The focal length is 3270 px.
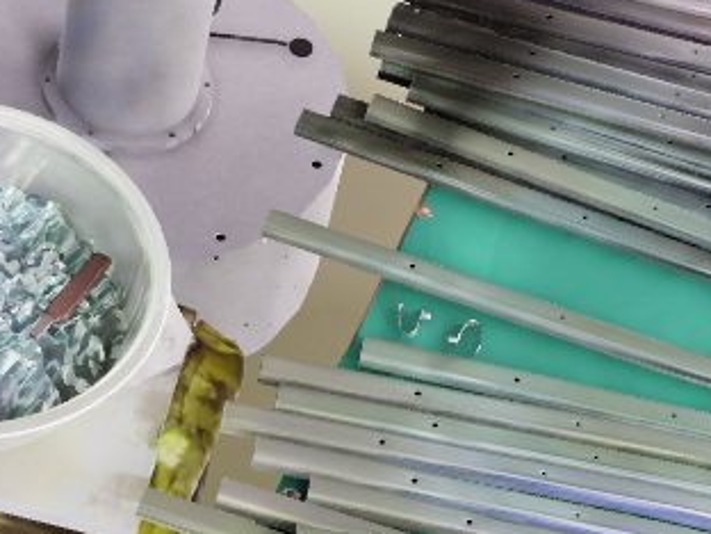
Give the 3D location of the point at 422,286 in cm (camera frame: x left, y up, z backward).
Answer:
(-6.0, -1.7, -293.8)

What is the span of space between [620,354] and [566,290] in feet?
0.291

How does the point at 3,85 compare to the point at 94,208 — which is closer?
the point at 94,208

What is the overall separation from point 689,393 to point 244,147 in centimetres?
85.0

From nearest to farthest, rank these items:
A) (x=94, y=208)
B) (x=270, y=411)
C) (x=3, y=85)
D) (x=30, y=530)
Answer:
(x=270, y=411)
(x=94, y=208)
(x=30, y=530)
(x=3, y=85)

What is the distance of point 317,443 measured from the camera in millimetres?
2799

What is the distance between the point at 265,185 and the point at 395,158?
1.894 ft

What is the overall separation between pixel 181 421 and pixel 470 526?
13.24 inches

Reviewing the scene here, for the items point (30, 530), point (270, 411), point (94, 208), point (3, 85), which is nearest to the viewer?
point (270, 411)

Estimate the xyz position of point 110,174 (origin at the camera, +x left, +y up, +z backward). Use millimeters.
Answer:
(225, 85, -2995)

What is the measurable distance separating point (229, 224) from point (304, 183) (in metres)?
0.109

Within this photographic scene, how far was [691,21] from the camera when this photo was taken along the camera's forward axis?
3163 mm

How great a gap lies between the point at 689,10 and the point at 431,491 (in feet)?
2.073

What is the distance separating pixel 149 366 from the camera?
3.012 metres

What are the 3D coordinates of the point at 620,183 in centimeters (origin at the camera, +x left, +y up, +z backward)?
(-24.7, 7.8, -305.3)

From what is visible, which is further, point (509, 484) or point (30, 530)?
point (30, 530)

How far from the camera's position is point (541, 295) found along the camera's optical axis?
2.968m

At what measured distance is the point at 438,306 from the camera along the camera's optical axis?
9.643 feet

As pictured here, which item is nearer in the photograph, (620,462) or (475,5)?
(620,462)

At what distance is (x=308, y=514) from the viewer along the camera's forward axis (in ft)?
9.005

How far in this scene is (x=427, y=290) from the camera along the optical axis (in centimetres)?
294.1

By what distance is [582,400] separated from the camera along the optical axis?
2.875 metres

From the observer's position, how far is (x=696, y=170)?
3063 millimetres
